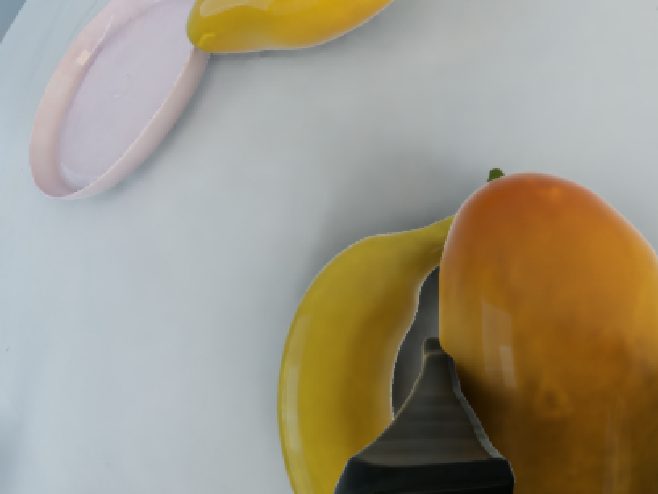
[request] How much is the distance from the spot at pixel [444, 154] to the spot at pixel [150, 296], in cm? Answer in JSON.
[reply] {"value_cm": 16.2}
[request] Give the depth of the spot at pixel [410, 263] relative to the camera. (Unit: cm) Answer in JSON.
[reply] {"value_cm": 14.5}
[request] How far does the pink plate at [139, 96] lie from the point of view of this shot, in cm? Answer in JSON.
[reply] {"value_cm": 27.0}
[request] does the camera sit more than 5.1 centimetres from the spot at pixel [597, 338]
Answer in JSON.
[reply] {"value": true}
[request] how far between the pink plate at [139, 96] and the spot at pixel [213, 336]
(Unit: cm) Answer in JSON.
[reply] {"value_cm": 17.4}
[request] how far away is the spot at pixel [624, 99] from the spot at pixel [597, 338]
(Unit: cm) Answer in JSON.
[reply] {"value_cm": 12.8}
